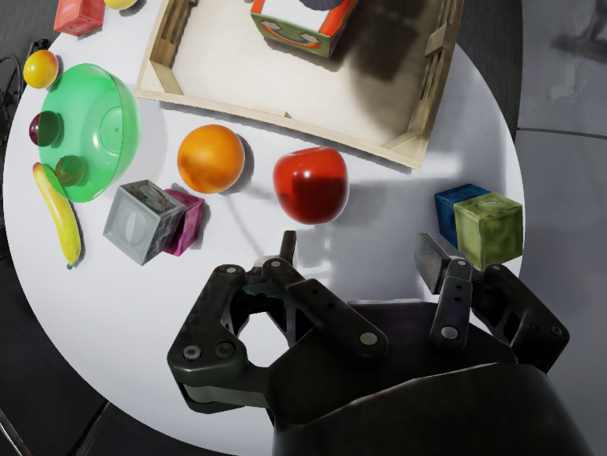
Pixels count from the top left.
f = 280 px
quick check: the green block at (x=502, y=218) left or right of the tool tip right
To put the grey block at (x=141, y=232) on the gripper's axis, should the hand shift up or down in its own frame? down
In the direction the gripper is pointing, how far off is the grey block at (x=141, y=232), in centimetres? 4.1
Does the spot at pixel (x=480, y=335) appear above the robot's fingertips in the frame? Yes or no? no
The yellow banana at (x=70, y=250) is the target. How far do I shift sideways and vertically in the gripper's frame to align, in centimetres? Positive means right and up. (-39.1, -8.2)
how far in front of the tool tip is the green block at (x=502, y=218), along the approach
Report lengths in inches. 1.7
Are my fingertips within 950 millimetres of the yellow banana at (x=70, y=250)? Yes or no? yes
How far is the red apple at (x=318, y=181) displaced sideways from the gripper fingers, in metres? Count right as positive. -0.021
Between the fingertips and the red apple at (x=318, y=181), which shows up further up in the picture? the red apple at (x=318, y=181)
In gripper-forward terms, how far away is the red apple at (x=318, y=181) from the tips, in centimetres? 7.5
